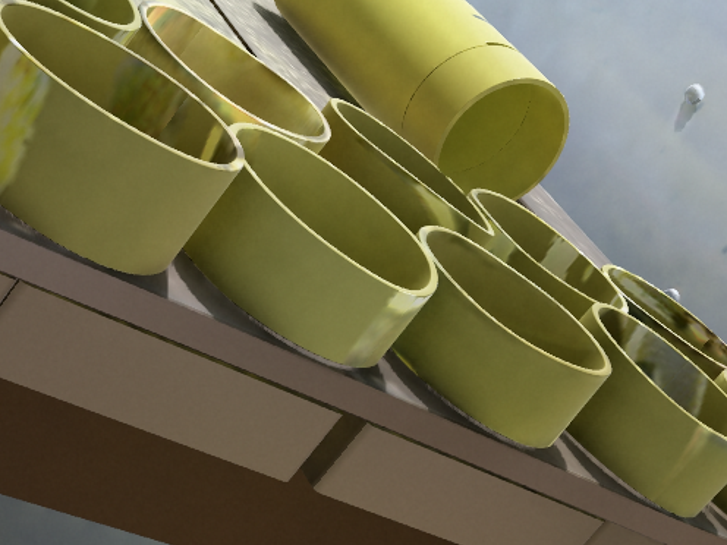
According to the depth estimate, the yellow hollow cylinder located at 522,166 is 0.574 meters from the camera.
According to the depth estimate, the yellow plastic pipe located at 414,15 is 0.565 meters from the camera.
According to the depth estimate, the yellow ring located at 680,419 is 0.378 meters from the camera.
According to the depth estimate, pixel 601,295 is 0.458 meters from the camera.
